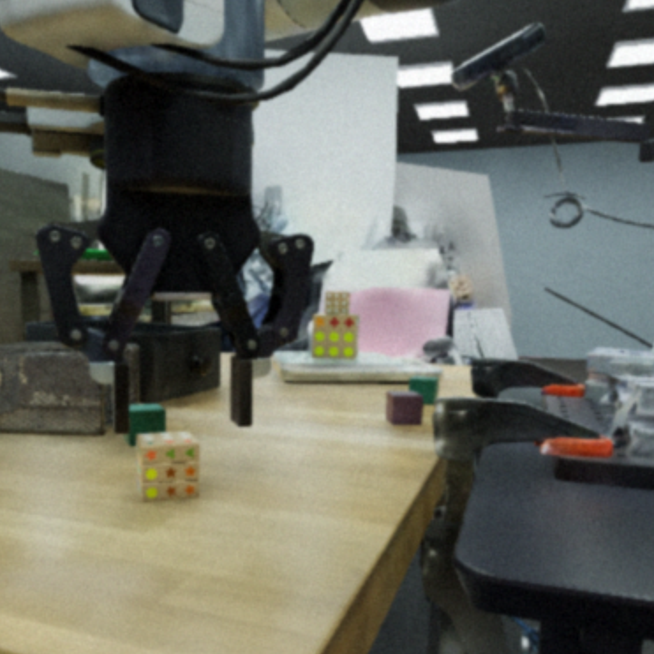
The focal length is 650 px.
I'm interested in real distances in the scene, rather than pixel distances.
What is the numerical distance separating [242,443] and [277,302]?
13.7 cm

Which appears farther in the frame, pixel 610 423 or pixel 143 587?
pixel 610 423

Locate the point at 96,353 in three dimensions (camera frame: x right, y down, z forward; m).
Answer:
(-0.117, 0.014, 0.320)

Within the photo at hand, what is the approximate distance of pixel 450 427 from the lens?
1.367 feet

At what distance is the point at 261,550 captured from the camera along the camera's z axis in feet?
0.877

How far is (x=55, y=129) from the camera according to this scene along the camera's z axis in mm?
371

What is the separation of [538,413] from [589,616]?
0.173 meters

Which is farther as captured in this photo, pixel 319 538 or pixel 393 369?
pixel 393 369

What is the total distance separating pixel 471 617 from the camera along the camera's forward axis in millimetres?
410

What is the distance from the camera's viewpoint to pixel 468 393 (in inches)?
28.90

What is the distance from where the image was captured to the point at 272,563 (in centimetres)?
25.5

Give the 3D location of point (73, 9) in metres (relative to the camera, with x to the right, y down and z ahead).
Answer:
(-0.097, -0.121, 0.251)

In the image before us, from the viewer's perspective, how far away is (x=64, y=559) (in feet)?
0.820

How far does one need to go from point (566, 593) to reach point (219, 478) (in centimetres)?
19.8

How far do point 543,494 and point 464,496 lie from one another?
6.5cm

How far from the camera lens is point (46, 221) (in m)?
1.068

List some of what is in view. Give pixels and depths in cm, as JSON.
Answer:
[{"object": "kitchen scale", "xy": [305, 365], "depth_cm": 77.2}, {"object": "patterned cube", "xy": [341, 339], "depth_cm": 82.5}, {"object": "small cube", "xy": [164, 469], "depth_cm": 32.5}]

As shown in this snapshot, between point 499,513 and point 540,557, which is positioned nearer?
point 540,557
